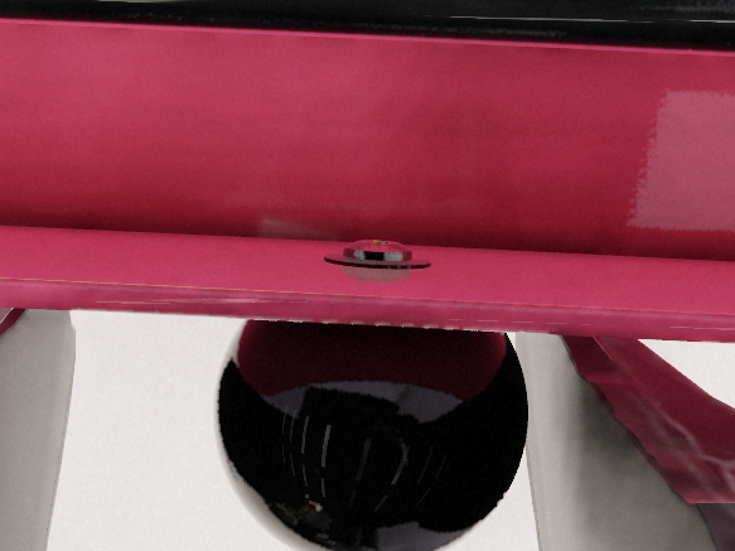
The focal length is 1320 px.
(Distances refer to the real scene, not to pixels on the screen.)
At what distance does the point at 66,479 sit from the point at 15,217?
15.2cm

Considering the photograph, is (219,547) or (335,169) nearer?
(335,169)

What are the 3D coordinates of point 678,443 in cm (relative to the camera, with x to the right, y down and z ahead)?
(2.3, 1.3, 10.0)

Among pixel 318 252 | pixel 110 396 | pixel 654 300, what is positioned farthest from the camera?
pixel 110 396

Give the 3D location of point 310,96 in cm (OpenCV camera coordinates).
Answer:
(-0.6, -2.0, 14.6)

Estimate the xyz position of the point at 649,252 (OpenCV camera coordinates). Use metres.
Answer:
(0.031, -0.002, 0.149)

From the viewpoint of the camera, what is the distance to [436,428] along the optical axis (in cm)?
11.6

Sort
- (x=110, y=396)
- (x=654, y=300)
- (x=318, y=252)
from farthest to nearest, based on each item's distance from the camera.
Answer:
(x=110, y=396) → (x=318, y=252) → (x=654, y=300)

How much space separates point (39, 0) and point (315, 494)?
1.93 inches

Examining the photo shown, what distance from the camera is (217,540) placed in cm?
29.0

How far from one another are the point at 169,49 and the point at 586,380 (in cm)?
6.0

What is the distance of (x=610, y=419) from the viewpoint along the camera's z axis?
108mm

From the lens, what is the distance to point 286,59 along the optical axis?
0.477ft

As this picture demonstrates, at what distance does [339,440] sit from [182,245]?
3.2cm

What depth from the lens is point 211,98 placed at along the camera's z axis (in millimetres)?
146

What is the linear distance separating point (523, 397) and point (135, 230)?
0.161 feet

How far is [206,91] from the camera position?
0.477 ft

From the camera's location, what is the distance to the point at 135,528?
0.289 meters

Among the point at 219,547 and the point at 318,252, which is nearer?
the point at 318,252

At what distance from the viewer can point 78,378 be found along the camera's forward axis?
285mm

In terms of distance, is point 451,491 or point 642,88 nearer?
point 451,491

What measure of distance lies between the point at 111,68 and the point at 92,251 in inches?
1.11

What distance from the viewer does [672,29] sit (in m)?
0.093
